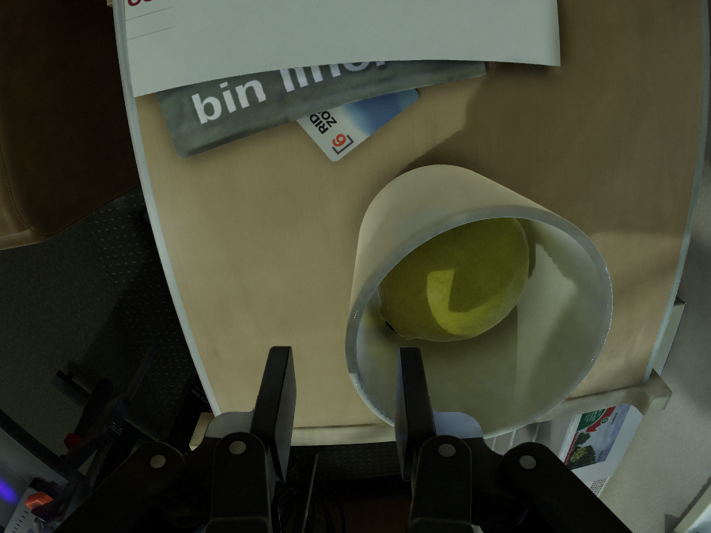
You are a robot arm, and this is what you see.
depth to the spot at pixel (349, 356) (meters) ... 0.124
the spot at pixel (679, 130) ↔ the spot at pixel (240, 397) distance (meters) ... 0.339
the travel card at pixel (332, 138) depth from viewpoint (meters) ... 0.192
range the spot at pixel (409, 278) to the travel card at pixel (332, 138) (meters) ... 0.082
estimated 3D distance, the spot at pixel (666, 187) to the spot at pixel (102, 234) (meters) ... 1.129
